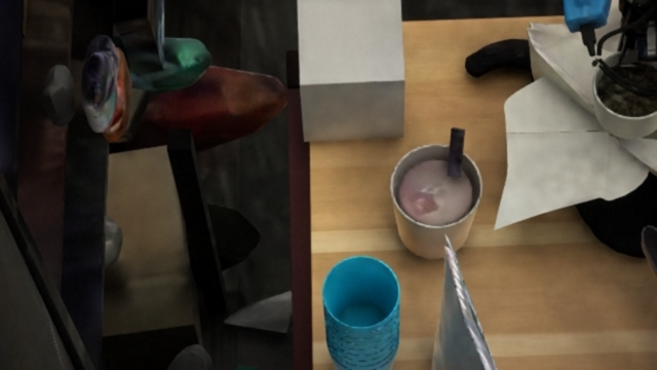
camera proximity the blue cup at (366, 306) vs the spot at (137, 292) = the blue cup at (366, 306)
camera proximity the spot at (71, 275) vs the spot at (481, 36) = the spot at (481, 36)
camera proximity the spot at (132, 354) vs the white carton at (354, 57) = the white carton at (354, 57)
